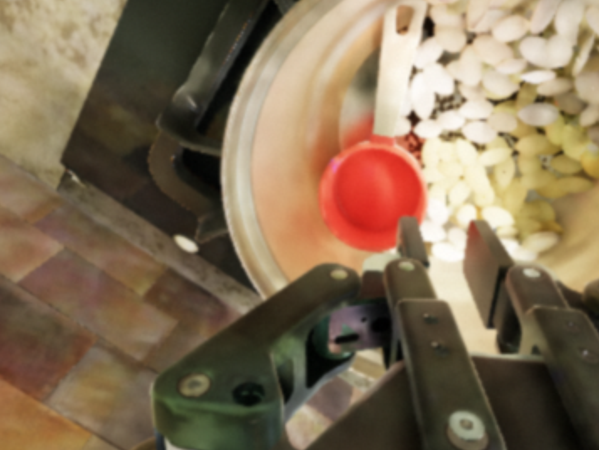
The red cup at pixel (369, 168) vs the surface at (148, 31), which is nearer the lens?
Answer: the red cup at pixel (369, 168)
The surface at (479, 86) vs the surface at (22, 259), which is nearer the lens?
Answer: the surface at (479, 86)
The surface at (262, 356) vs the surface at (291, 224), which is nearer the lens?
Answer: the surface at (262, 356)
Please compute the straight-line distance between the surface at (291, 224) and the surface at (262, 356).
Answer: 13.0 cm
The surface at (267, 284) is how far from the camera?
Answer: 19.9 cm
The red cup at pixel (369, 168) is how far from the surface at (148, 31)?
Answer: 17.6 cm
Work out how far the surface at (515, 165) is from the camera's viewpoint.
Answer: 22.6 cm
